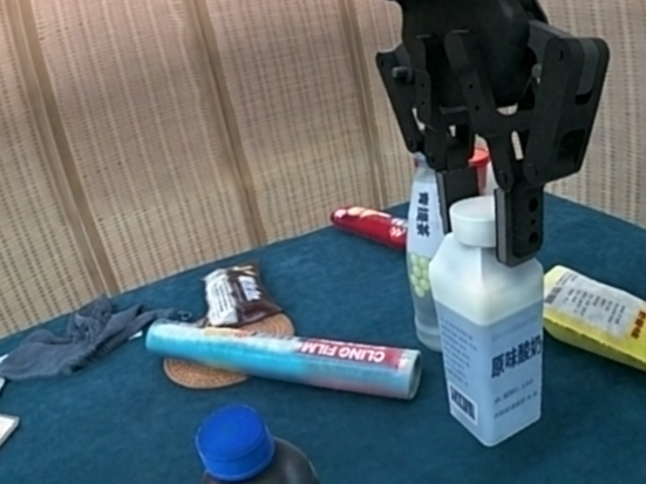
what is distance of the white bottle located at (502,358) to the camera
Answer: roughly 225 mm
I want to know how far the grey cloth located at (70,353) is from the spot at pixel (583,478).
Answer: roughly 577 mm
i need the depth for the grey cloth located at (70,353)
Answer: roughly 526 mm
How much farther away does the red snack packet located at (362,223) sit than the plastic food wrap roll located at (255,348)?
Answer: roughly 293 mm
